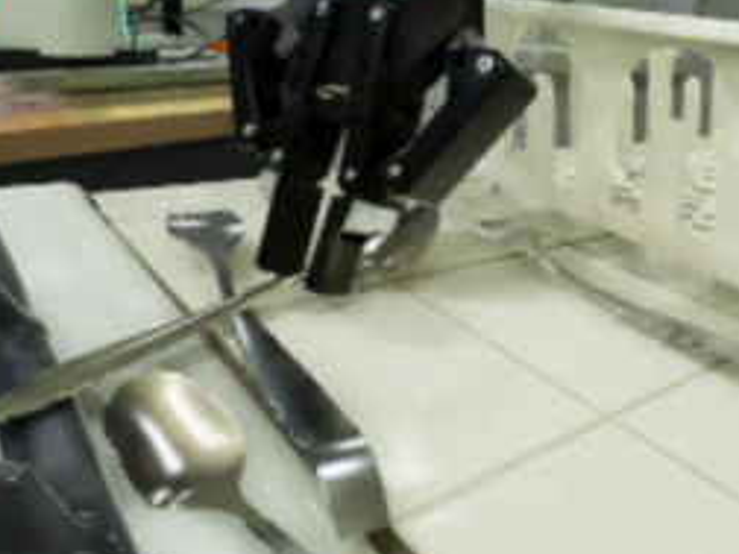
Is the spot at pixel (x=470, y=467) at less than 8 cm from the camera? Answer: no
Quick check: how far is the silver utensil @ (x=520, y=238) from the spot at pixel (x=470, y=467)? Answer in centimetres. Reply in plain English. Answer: The real-world distance between the silver utensil @ (x=520, y=238) and the spot at pixel (x=470, y=467) is approximately 14.8 cm.
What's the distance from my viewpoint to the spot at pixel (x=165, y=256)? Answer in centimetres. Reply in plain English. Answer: The distance between the camera and the spot at pixel (x=165, y=256) comes out to 29.8 cm.
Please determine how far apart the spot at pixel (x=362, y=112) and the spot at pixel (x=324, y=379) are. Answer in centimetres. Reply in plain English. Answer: A string stretched from the spot at pixel (x=362, y=112) to the spot at pixel (x=324, y=379) would measure 9.2 cm.
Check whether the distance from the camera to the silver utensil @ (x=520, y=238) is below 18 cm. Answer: no
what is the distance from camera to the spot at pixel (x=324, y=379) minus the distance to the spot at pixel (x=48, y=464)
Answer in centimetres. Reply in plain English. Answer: Along the viewing axis, the spot at pixel (x=324, y=379) lies beyond the spot at pixel (x=48, y=464) by 3.8 cm.
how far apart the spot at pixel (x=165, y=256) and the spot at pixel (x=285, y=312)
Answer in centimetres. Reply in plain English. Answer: The distance separating the spot at pixel (x=165, y=256) and the spot at pixel (x=285, y=312) is roughly 7.1 cm.
